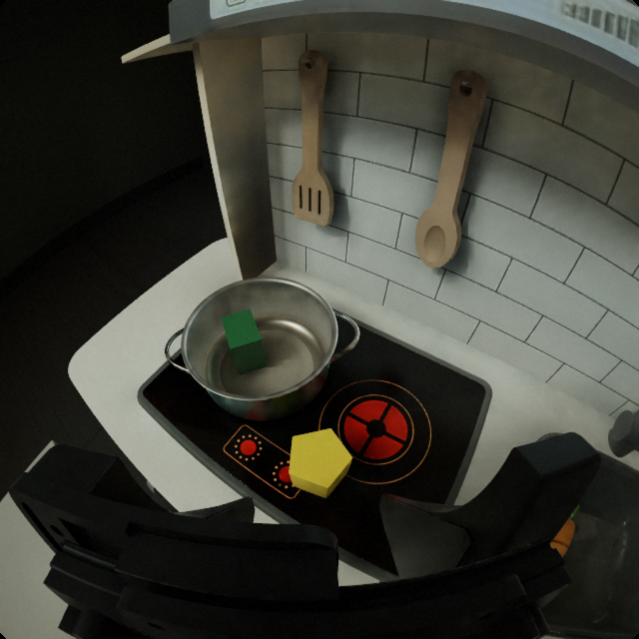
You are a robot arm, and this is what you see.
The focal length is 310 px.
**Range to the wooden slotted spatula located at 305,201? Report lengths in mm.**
263 mm

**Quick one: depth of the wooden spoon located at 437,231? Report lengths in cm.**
21.4 cm

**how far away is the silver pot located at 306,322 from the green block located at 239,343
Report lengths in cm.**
7.6 cm

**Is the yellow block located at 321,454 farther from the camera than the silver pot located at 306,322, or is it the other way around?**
the silver pot

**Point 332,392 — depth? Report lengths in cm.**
25.2 cm

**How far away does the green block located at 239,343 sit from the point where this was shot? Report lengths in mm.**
234 mm

